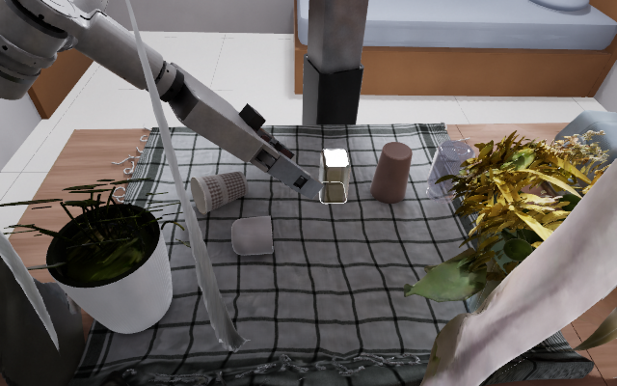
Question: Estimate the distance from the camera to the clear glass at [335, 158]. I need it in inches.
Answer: approximately 29.4in

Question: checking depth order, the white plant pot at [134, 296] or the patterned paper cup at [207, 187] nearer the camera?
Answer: the white plant pot

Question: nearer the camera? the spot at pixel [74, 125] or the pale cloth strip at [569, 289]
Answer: the pale cloth strip at [569, 289]

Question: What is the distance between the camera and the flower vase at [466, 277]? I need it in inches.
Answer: approximately 18.4in

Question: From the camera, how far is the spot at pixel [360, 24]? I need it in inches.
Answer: approximately 40.6in

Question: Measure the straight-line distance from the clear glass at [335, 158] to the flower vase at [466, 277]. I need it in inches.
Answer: approximately 14.0in

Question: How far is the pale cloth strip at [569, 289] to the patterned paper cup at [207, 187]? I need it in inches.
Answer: approximately 22.8in

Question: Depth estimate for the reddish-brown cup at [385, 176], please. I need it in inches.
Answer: approximately 29.9in

